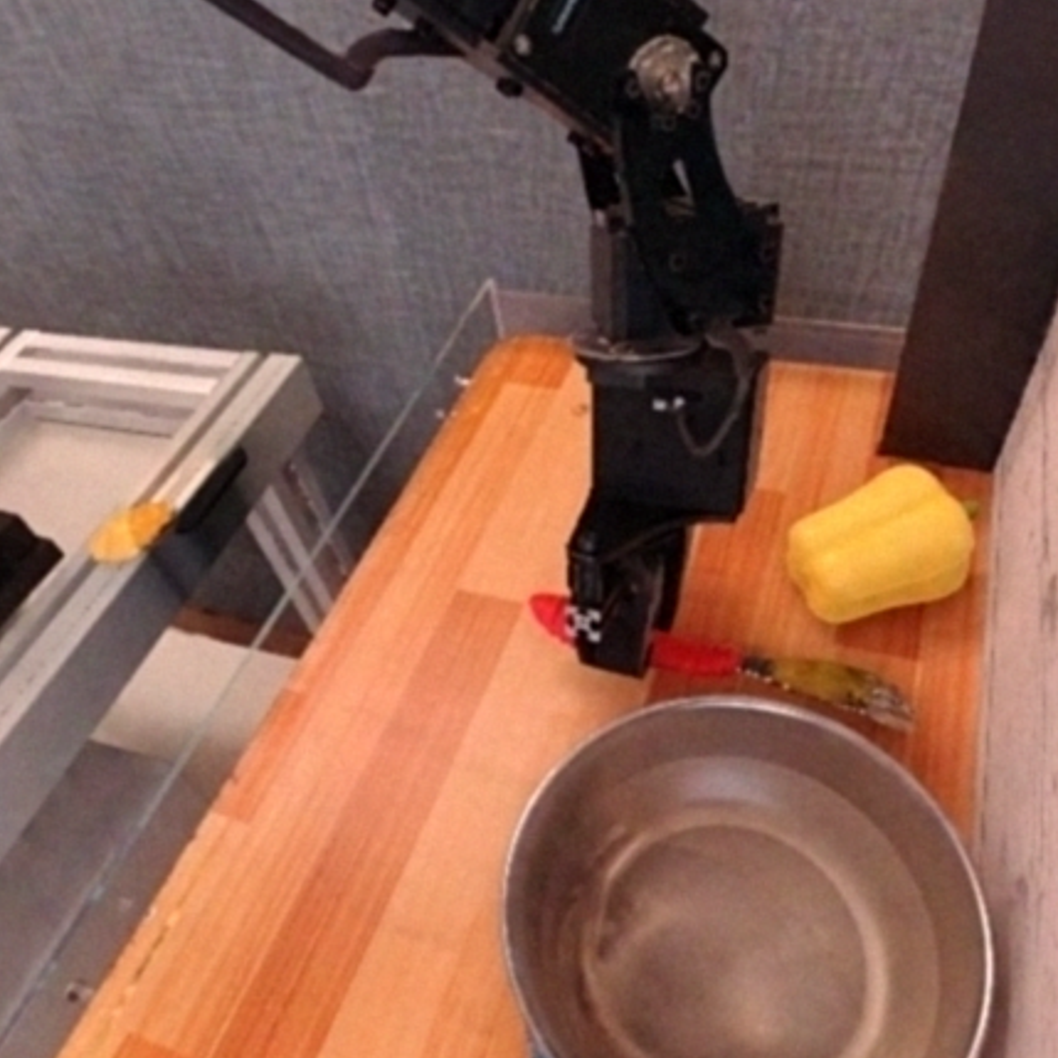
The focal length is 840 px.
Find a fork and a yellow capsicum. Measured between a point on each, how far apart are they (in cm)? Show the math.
Fork: at (686, 659), depth ≈ 28.8 cm
Yellow capsicum: at (874, 529), depth ≈ 29.5 cm
Gap across the image ≈ 8.1 cm
Depth gap = 29.5 - 28.8 = 0.7 cm
Straight-line distance = sqrt(gap across the image^2 + depth gap^2) = sqrt(8.1^2 + 0.7^2) = 8.1 cm
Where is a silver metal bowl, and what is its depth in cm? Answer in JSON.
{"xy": [775, 938], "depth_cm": 24.3}
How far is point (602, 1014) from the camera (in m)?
0.236
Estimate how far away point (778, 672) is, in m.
0.281
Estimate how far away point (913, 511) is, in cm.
29.3
